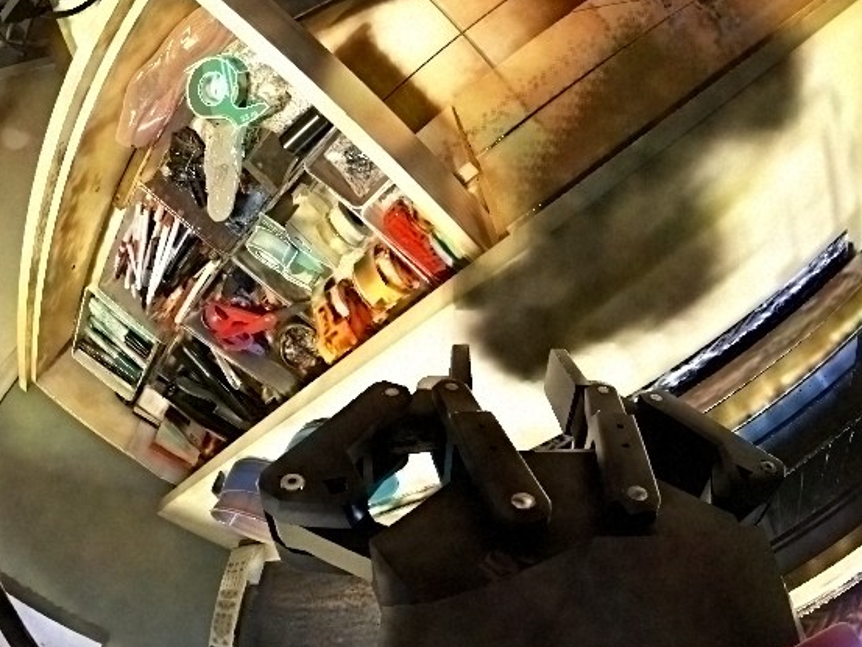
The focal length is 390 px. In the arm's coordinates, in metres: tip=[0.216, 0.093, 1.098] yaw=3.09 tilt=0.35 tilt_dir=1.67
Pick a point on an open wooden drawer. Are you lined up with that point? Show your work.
Open wooden drawer: at (97, 75)
Going straight down, the gripper lands at: (442, 96)
Offset right in the picture ≈ -0.331 m
Offset up in the picture ≈ 0.140 m
Picture right, in the arm's axes = (cos(yaw), sin(yaw)) = (cos(3.09), sin(3.09)) = (-0.999, 0.052)
Picture up, in the arm's axes = (-sin(yaw), cos(yaw)) = (-0.052, -0.999)
Move = offset right × picture right + offset up × picture up = -0.331 × (-0.999, 0.052) + 0.140 × (-0.052, -0.999) = (0.323, -0.157) m
New position = tip + move = (0.216, 0.093) + (0.323, -0.157) = (0.539, -0.064) m
Distance to move = √(0.323² + (-0.157)²) = 0.359 m
Lined up (within 0.02 m)? 0.359 ≥ 0.02, so no
